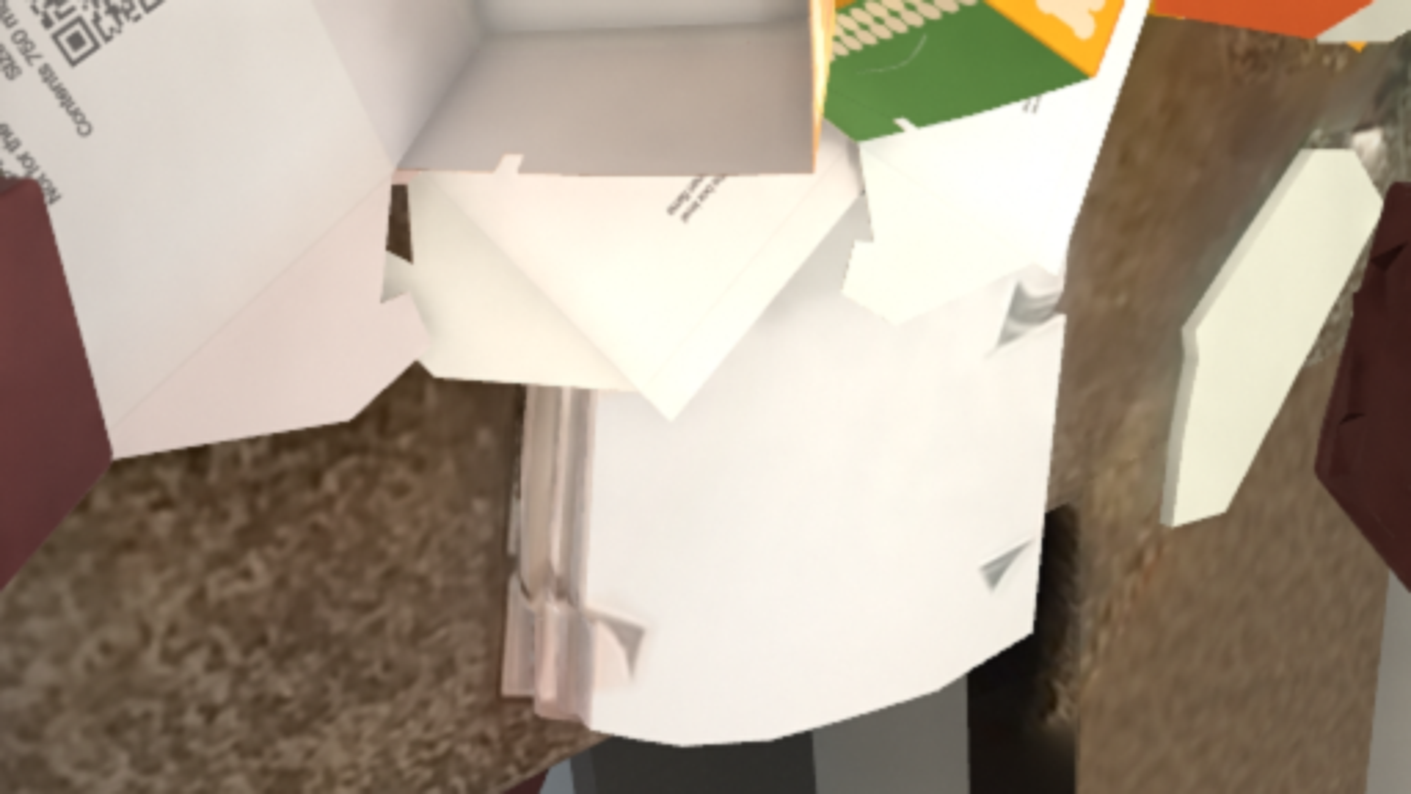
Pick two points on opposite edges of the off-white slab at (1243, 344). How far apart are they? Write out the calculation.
True size ≈ 27.0 cm
Opposite edges: (1163, 498), (1345, 149)
Size in pixels = √((1345 − 1163)² + (498 − 149)²) = 394 px
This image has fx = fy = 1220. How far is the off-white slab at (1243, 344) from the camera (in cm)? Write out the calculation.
Depth = focal length × true size ÷ size in pixels = 1220 × 27.0 ÷ 394 = 83.6 cm
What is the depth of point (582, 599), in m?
0.470
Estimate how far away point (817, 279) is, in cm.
51.0
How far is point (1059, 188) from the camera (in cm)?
49.9
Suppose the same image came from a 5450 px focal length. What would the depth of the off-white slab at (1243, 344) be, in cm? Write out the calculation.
Depth = focal length × true size ÷ size in pixels = 5450 × 27.0 ÷ 394 = 373.5 cm
